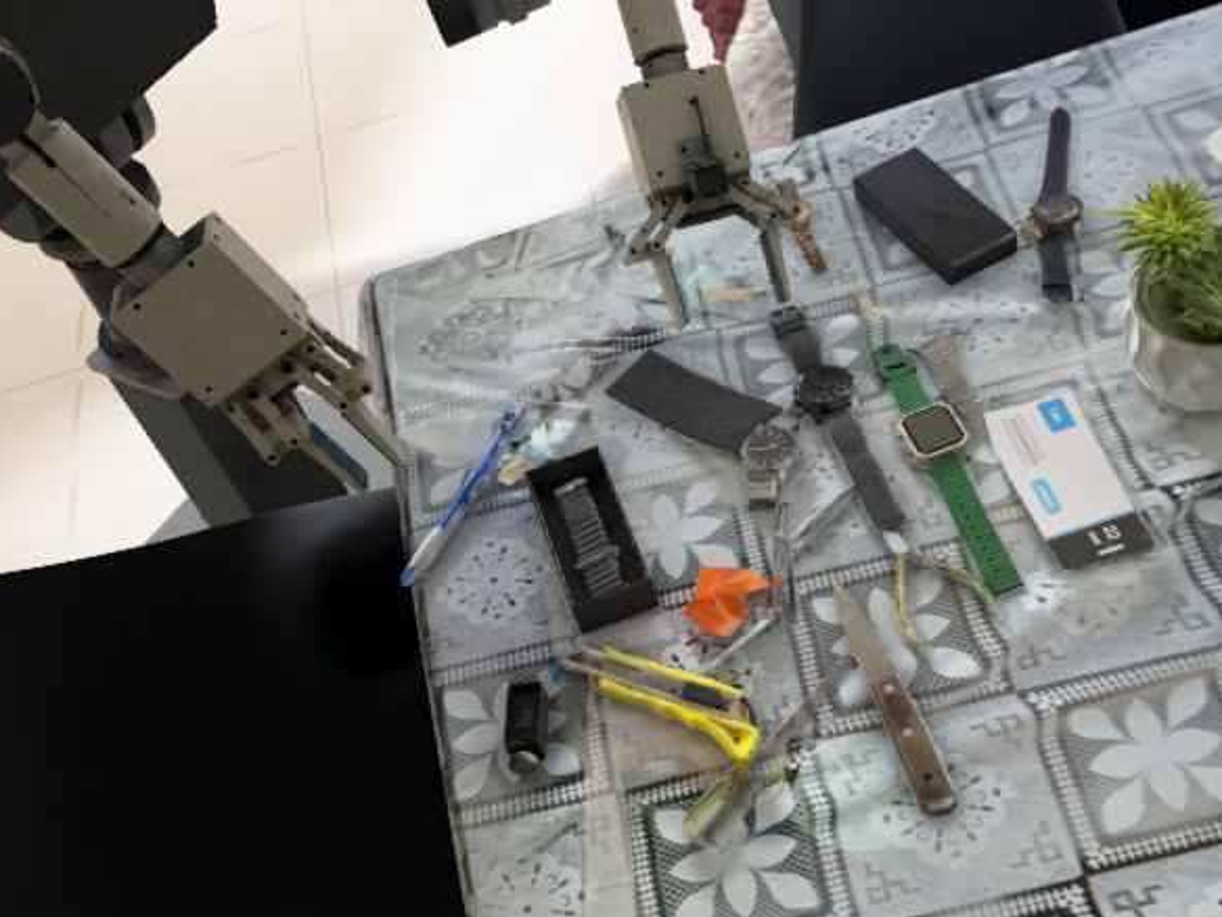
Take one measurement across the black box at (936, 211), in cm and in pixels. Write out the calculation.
Real size ≈ 7.3 cm
Edge pixels: (906, 246), (961, 184)
Size in pixels = √((961 - 906)² + (246 - 184)²) = 83 px
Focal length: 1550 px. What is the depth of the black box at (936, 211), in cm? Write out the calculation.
Distance from the camera = focal length · real size / size in pixels = 1550 · 7.3 / 83 = 136.3 cm
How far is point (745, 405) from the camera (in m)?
1.235
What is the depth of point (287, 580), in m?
1.459
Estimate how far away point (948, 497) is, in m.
1.136
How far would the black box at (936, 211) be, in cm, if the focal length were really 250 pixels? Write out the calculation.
Distance from the camera = focal length · real size / size in pixels = 250 · 7.3 / 83 = 22.0 cm
